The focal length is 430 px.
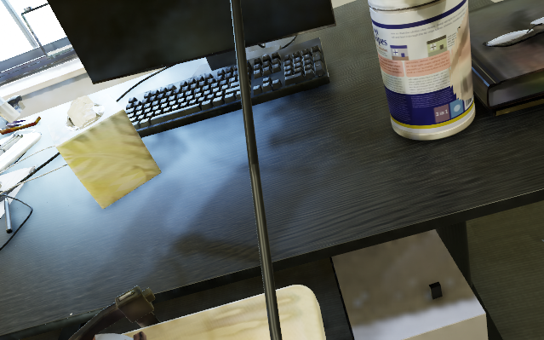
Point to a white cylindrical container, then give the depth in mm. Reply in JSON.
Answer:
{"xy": [432, 74], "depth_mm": 502}

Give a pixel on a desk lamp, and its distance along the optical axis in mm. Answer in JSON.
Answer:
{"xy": [24, 148], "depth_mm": 1013}

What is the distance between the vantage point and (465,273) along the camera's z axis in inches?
42.13

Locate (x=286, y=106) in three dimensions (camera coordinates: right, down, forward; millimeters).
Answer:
(26, -113, 768)

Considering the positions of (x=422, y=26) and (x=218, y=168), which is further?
(x=218, y=168)

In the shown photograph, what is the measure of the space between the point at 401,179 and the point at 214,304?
3.471 feet

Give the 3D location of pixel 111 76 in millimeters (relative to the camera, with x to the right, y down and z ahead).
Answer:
(-340, -199, 911)

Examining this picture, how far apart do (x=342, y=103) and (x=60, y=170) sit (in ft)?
1.919

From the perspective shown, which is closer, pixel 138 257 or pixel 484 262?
pixel 138 257

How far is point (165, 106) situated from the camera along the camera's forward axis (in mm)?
866

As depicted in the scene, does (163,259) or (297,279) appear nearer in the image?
(163,259)

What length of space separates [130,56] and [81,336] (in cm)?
60.9

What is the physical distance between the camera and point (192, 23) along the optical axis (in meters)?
0.807

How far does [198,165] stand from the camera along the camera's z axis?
708 millimetres

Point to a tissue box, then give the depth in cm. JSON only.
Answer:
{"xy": [95, 147], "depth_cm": 65.5}

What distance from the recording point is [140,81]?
1.126 meters

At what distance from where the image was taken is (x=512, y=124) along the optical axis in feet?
1.757

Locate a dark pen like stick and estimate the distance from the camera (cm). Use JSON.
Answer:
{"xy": [8, 210], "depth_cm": 79.0}

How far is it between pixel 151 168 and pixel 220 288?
85.7 centimetres

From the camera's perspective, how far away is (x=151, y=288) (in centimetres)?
51.9

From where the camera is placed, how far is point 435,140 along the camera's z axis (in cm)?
56.1

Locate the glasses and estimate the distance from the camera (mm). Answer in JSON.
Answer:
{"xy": [516, 35], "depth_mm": 558}
